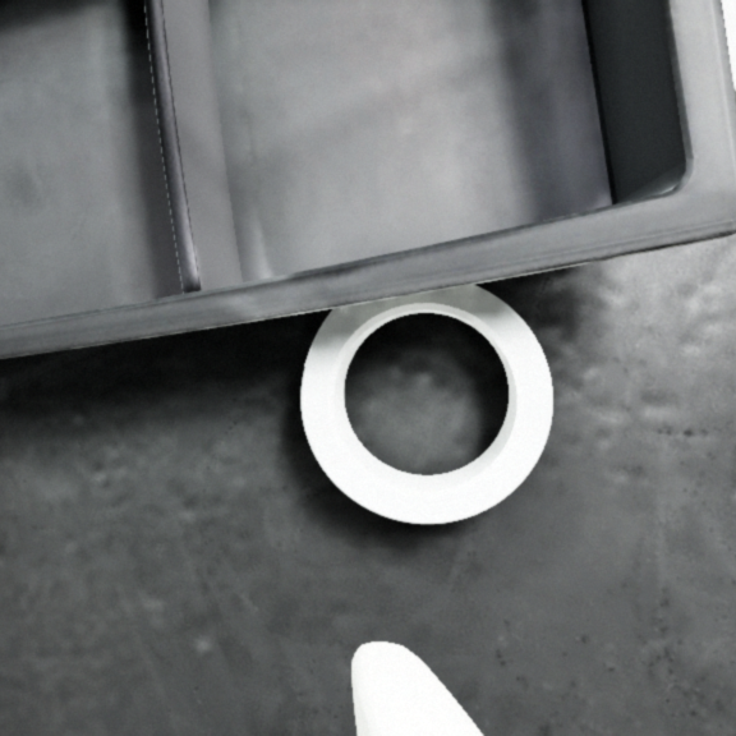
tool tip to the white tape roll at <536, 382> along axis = 5 cm
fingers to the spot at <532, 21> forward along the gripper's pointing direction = 10 cm
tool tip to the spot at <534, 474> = 8 cm
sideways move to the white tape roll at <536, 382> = Right by 5 cm
